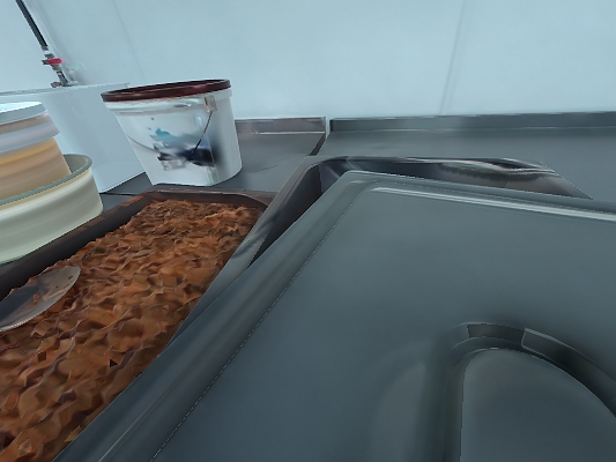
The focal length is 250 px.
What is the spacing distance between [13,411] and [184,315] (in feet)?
0.448

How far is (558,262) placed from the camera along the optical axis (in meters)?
0.157

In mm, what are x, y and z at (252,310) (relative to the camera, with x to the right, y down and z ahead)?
(-36, 50, 157)

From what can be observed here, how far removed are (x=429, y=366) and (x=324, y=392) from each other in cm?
5.0

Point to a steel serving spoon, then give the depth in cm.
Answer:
(9, 314), 27.4 cm

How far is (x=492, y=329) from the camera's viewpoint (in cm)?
12.8

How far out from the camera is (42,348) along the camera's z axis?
0.782 feet

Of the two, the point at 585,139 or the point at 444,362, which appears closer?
the point at 444,362

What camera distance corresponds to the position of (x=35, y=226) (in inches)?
16.72

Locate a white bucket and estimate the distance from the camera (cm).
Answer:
(177, 141), 54.8 cm

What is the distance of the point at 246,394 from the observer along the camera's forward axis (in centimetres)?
10.7

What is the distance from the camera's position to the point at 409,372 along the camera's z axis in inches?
4.31

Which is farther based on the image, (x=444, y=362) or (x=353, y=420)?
(x=444, y=362)

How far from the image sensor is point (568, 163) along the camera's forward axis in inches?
23.65

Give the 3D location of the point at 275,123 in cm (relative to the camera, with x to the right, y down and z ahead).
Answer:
(-13.6, -45.0, 102.1)

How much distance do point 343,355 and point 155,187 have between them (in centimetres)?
53.5

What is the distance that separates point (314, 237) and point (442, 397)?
13.8 cm

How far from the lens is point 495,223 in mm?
195
